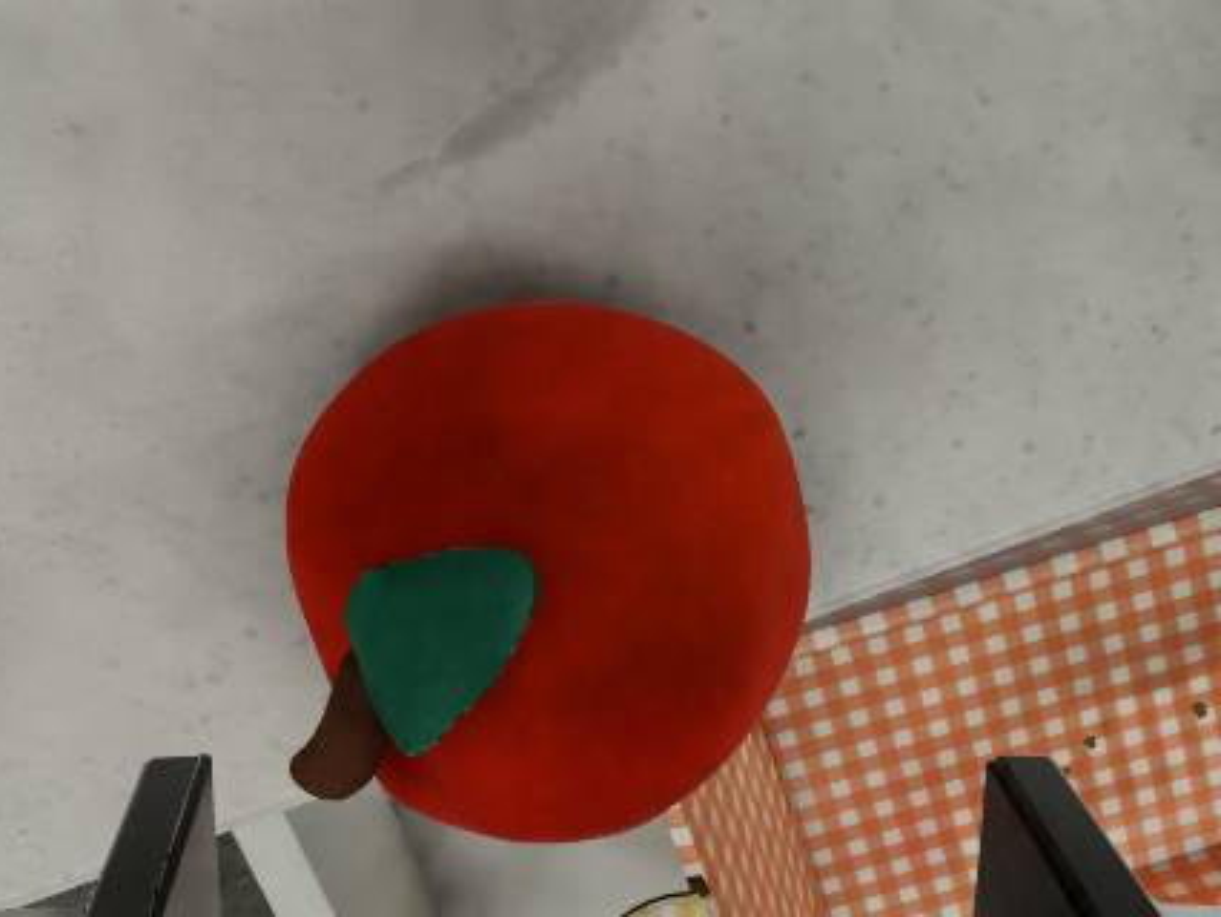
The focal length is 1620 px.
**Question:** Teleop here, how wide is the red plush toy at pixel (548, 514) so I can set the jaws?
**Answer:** 0.077 m.

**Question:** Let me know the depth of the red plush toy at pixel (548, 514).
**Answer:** 0.208 m.

